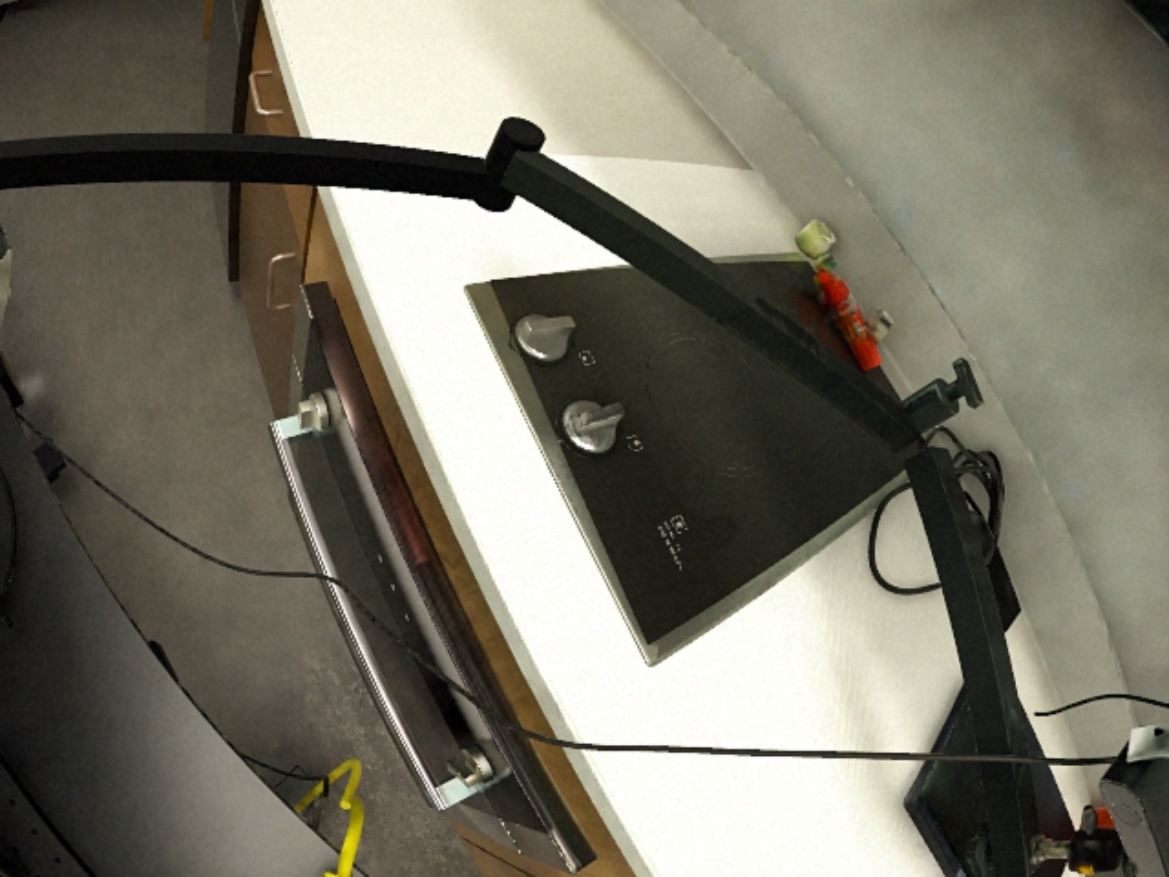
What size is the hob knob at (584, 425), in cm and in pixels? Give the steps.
Physical size ~ 3.9 cm
Endpoints: (562, 424), (615, 428)
Size in pixels = sqrt((615 - 562)**2 + (428 - 424)**2) = 53 px
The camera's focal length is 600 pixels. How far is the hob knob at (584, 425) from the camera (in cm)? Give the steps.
Distance = focal length * physical size / size in pixels = 600 * 3.9 / 53 = 44.2 cm
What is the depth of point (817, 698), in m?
0.416
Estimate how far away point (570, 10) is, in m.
0.827
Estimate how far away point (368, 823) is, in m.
0.915
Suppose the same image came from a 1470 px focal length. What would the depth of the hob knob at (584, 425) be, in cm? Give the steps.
Distance = focal length * physical size / size in pixels = 1470 * 3.9 / 53 = 108.2 cm
